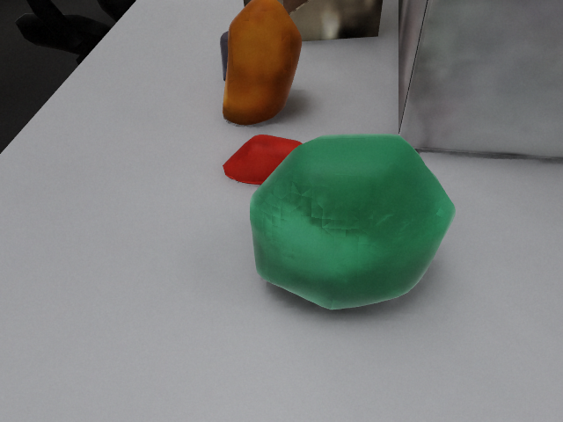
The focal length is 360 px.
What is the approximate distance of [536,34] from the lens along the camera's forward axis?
7.29 inches

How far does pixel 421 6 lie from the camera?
0.208 meters

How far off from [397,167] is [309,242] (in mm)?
41

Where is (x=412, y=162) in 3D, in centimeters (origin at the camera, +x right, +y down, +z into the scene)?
(4.6, -1.7, 12.7)

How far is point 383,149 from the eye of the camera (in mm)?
124

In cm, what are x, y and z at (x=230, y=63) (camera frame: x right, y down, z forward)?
(-3.6, -10.6, 25.8)

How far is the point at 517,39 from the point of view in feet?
0.618

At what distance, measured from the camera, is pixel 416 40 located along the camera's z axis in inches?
8.44

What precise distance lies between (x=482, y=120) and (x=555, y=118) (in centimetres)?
3.9

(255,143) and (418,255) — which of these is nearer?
(418,255)

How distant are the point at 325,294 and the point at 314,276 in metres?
0.014

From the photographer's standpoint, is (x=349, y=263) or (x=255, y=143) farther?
(x=255, y=143)

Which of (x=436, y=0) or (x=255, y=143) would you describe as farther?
(x=255, y=143)

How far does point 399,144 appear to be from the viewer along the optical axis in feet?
0.415

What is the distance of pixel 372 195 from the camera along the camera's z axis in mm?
119

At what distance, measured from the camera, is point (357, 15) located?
36.1 centimetres

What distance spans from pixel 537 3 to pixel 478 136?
0.262 ft
